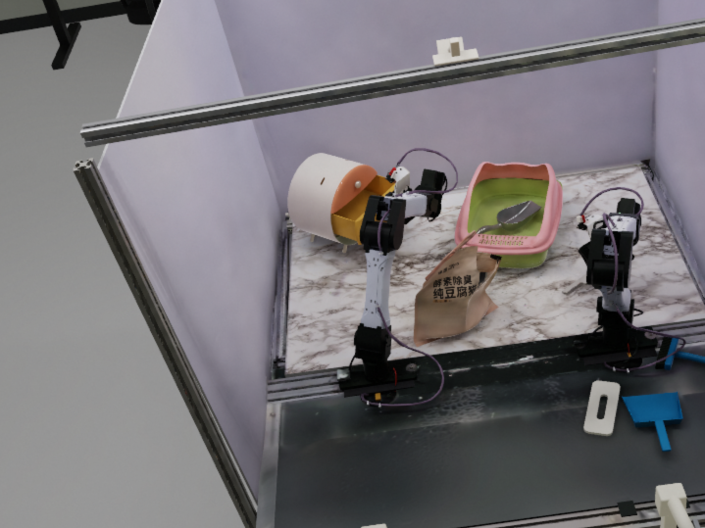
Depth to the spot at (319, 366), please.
2.52 metres
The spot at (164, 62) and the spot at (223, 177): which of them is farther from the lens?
The spot at (223, 177)
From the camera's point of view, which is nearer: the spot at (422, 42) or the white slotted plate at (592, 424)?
The white slotted plate at (592, 424)
